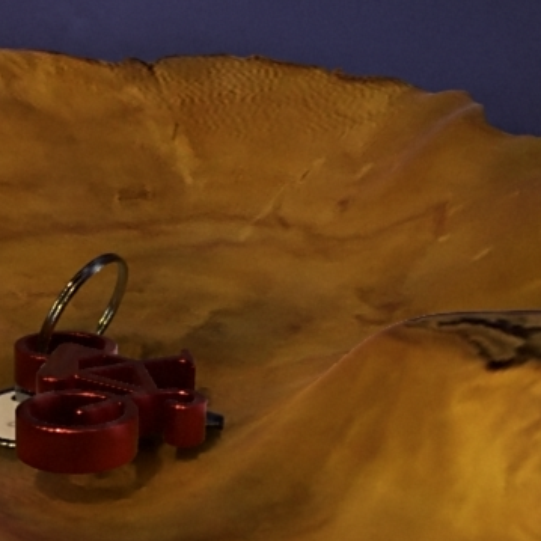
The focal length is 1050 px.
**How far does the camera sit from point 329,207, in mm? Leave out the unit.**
294

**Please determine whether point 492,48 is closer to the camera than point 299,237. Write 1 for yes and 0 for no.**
0

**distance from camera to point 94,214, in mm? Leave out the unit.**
302

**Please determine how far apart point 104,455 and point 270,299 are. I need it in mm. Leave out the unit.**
98

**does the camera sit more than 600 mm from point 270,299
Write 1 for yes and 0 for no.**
0

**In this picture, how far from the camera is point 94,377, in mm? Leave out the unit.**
186

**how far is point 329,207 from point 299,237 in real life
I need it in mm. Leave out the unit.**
15

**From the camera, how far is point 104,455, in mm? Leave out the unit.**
164

